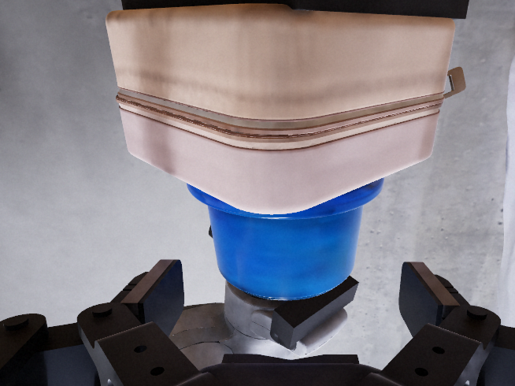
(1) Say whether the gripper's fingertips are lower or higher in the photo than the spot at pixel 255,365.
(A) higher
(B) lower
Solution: A
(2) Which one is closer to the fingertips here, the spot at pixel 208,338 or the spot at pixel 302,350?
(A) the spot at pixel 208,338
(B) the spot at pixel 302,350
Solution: B
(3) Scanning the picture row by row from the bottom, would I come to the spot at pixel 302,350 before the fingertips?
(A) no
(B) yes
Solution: B
